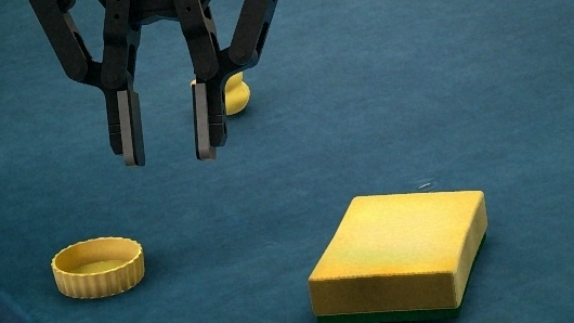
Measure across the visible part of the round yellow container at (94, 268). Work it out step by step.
Real size ~ 4.6 cm
Edge pixels: (54, 276), (143, 259)
Size in pixels = sqrt((143 - 54)**2 + (276 - 259)**2) = 91 px
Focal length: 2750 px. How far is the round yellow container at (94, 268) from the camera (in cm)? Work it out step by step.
Depth = focal length * real size / size in pixels = 2750 * 4.6 / 91 = 139.0 cm
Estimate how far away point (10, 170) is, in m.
1.569
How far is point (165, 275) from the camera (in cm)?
139.8
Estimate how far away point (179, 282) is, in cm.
138.8
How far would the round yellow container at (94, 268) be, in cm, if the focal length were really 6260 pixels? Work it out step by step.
Depth = focal length * real size / size in pixels = 6260 * 4.6 / 91 = 316.4 cm
